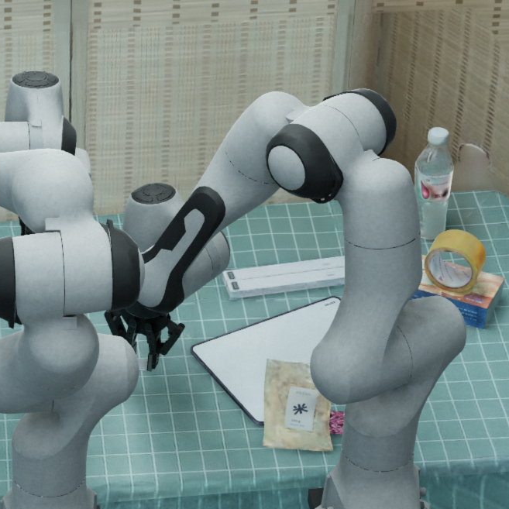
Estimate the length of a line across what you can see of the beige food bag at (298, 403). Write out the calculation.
Actual size: about 14.3 cm
Opposite edges: (297, 449), (300, 361)
Apparent size = sqrt((300 - 297)^2 + (449 - 361)^2) = 88 px
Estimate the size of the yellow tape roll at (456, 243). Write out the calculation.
Actual size: about 10.8 cm
Opposite edges: (441, 288), (468, 233)
Apparent size = sqrt((468 - 441)^2 + (288 - 233)^2) = 61 px
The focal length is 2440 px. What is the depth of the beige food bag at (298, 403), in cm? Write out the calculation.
Depth = focal length * actual size / apparent size = 2440 * 14.3 / 88 = 396.5 cm
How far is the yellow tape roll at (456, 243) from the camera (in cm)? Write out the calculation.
Depth = focal length * actual size / apparent size = 2440 * 10.8 / 61 = 432.0 cm
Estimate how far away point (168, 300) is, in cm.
370.0
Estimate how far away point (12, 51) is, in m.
4.176
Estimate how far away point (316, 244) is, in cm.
435.4
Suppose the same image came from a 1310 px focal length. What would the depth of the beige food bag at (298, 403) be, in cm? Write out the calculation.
Depth = focal length * actual size / apparent size = 1310 * 14.3 / 88 = 212.9 cm
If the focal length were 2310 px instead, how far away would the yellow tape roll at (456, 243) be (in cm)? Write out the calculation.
Depth = focal length * actual size / apparent size = 2310 * 10.8 / 61 = 409.0 cm
